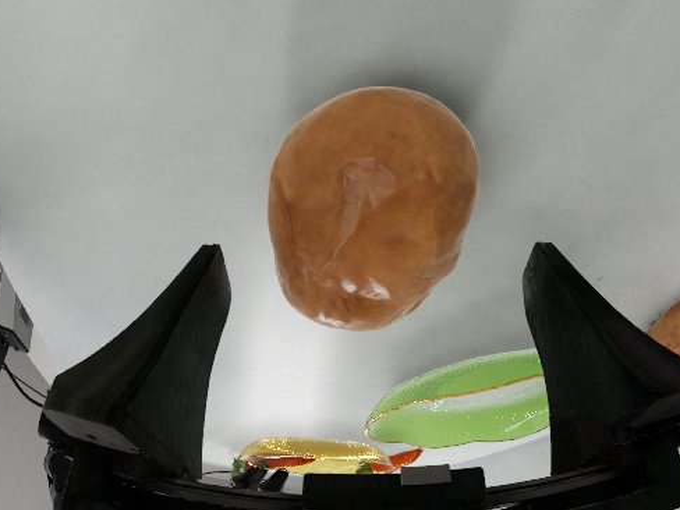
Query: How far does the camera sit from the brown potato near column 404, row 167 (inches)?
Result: approximately 4 in
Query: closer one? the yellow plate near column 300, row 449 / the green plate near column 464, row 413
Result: the green plate
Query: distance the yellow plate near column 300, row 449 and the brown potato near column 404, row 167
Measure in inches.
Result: approximately 20 in
